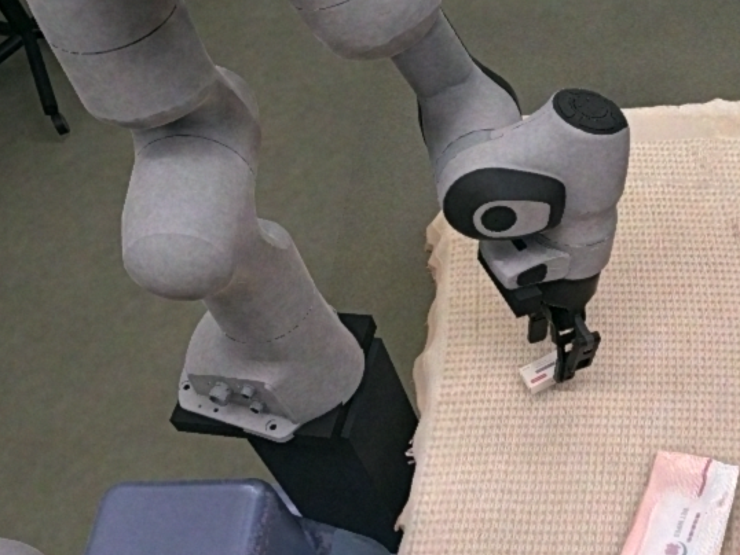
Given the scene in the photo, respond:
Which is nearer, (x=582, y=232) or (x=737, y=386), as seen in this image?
(x=582, y=232)

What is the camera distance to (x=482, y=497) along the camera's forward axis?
3.750 ft

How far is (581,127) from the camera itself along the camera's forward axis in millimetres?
932

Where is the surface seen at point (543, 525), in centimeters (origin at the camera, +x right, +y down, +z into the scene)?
(18.0, 25.8, 110.4)

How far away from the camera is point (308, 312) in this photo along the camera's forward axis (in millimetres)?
1162

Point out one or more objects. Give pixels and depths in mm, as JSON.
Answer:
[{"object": "pink wet wipes pack", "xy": [693, 504], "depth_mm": 1048}]

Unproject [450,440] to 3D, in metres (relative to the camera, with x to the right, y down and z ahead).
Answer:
(0.089, 0.182, 1.199)

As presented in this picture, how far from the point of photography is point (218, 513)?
3.894 ft

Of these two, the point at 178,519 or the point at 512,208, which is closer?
the point at 512,208

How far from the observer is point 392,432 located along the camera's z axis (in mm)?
1374

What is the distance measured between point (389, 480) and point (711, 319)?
45.5 cm

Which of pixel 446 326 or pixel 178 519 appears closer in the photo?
pixel 178 519

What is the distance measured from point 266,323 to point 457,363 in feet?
0.82

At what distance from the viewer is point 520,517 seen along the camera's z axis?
1117mm

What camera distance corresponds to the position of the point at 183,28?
2.933 ft

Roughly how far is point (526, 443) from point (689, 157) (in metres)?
0.46

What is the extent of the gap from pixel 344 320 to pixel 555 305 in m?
0.32

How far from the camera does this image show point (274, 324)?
113.4 cm
